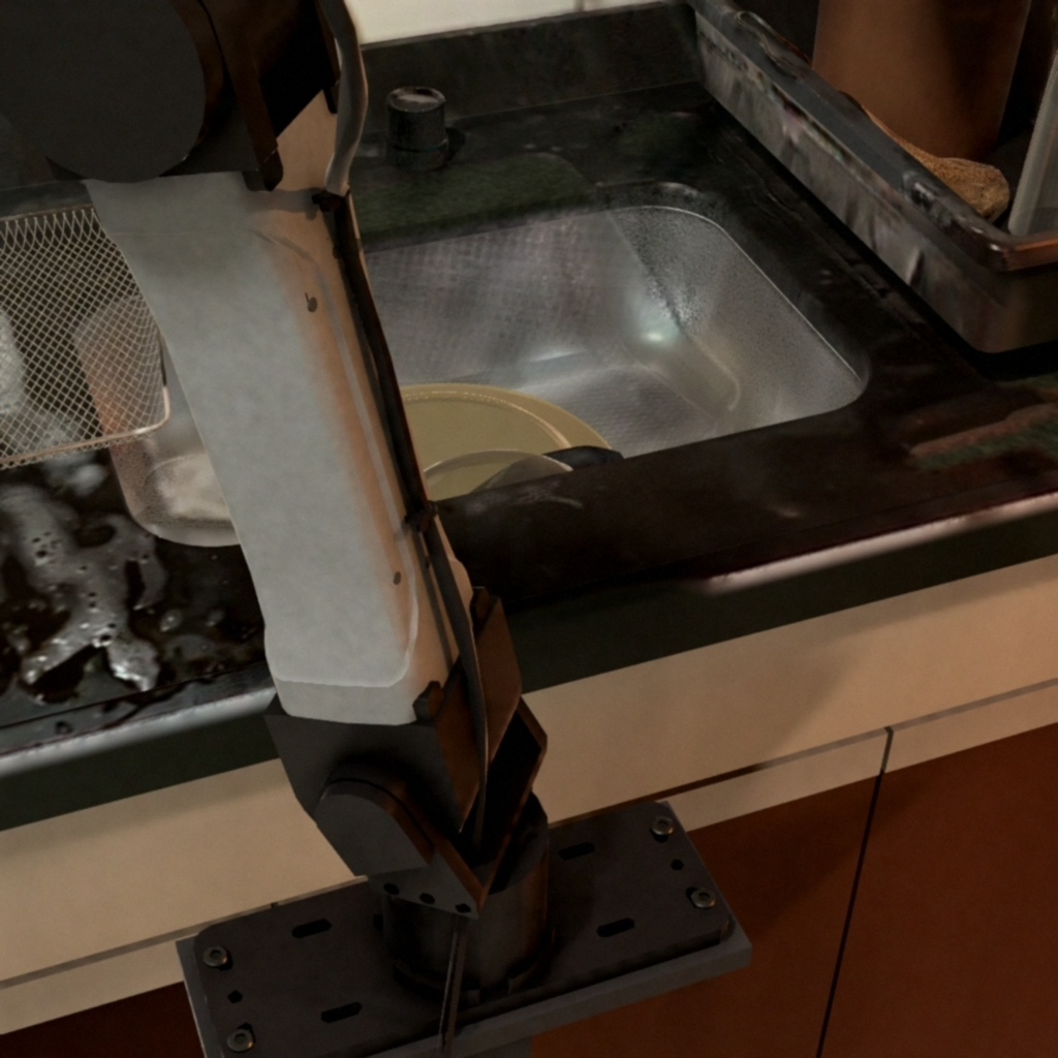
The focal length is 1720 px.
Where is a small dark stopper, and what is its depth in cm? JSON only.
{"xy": [414, 132], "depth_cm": 113.0}
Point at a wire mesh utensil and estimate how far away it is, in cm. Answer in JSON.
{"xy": [27, 455], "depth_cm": 87.6}
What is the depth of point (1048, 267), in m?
0.904
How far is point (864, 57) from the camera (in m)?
1.057
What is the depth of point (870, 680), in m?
0.992
